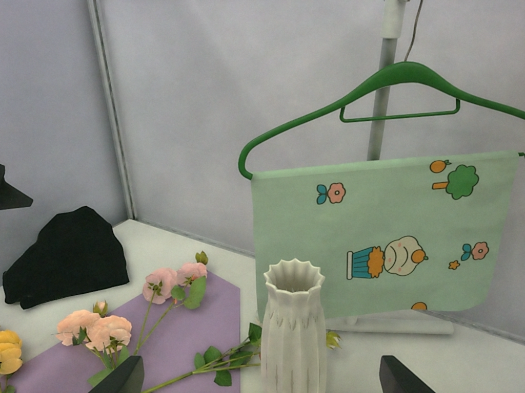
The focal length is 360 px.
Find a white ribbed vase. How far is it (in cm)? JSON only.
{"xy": [302, 349], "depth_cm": 41.2}
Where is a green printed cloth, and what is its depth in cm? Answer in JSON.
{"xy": [382, 236], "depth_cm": 51.5}
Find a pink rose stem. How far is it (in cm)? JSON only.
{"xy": [164, 288], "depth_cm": 71.7}
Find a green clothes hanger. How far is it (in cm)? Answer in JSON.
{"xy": [441, 84], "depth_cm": 42.5}
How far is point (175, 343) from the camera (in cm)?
63.1
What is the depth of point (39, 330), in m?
0.66
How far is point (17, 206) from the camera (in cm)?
46.2
